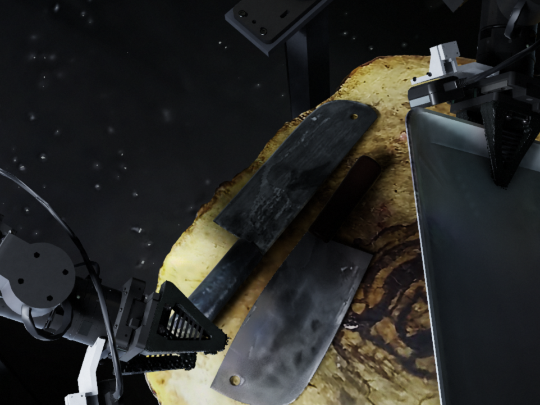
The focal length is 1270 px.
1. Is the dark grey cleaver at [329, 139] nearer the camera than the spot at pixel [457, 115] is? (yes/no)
No.
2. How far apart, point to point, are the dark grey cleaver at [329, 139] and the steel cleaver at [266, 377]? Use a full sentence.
The actual distance between the dark grey cleaver at [329, 139] and the steel cleaver at [266, 377] is close to 1.0 feet.
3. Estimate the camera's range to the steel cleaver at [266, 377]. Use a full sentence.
The range from the camera to the steel cleaver at [266, 377] is 4.7 feet.
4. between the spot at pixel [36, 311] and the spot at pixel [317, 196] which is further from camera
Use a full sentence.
Comparing how far the spot at pixel [36, 311] and the spot at pixel [317, 196] are from the camera, the farther is the spot at pixel [317, 196].
